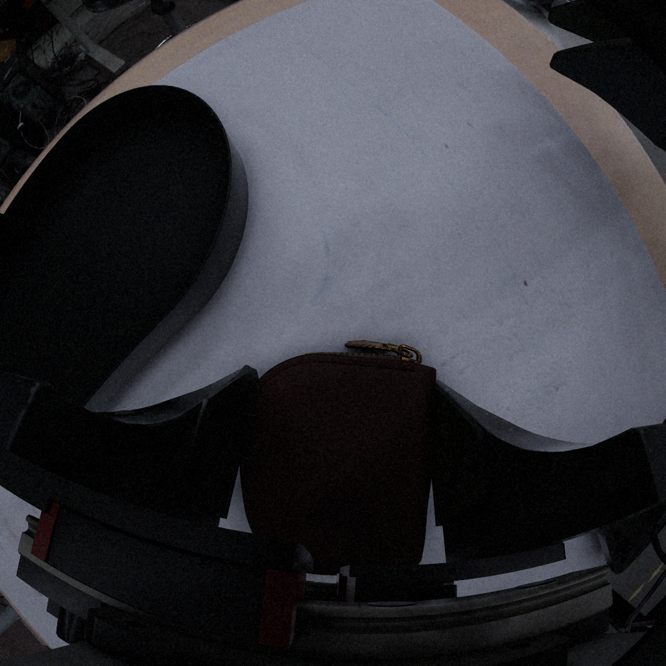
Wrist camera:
- further back: point (47, 277) or point (421, 460): point (47, 277)
- more remote of point (470, 566) and point (242, 187): point (242, 187)
- front-most of point (547, 508), point (636, 464): point (636, 464)
- point (97, 300) distance from viewpoint: 16.0cm
- spatial distance point (470, 566) to point (47, 277): 26.5cm
